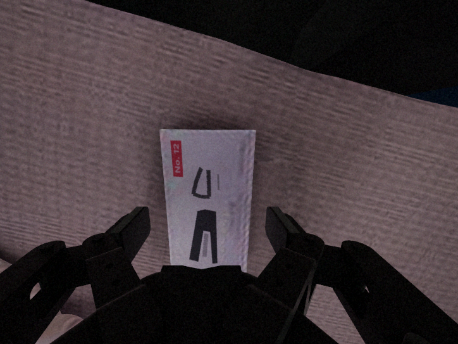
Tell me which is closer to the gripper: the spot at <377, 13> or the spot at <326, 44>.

The spot at <377, 13>.

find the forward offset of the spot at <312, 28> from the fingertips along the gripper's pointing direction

29.7 cm.

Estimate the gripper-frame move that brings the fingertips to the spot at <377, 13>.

16.9 cm right, 17.5 cm up and 9.4 cm forward.

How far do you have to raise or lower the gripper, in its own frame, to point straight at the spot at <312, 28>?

25.7 cm up.

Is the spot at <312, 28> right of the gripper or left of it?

Right.

